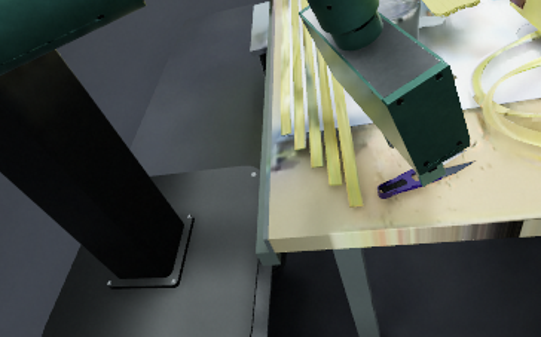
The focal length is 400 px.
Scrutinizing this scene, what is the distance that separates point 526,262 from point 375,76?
41.91 inches

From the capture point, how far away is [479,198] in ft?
1.370

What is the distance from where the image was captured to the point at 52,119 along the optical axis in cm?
56.5

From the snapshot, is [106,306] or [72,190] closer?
[72,190]

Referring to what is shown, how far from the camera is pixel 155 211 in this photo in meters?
0.828

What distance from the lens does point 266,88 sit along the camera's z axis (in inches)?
26.25

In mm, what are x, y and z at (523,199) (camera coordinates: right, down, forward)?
(242, 27, 406)

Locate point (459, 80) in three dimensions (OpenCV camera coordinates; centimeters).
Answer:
(24.2, -11.5, 51.9)

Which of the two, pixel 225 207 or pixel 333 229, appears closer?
pixel 333 229

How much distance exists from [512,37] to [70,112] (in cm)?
65.0

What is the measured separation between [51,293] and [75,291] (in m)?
0.604

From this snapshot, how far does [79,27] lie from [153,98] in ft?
6.458

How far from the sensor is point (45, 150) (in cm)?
56.6

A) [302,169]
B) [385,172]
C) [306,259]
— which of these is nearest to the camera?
[385,172]

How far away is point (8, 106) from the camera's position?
1.645ft

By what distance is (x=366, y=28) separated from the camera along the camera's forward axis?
27.1 cm

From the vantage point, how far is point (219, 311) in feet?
2.659
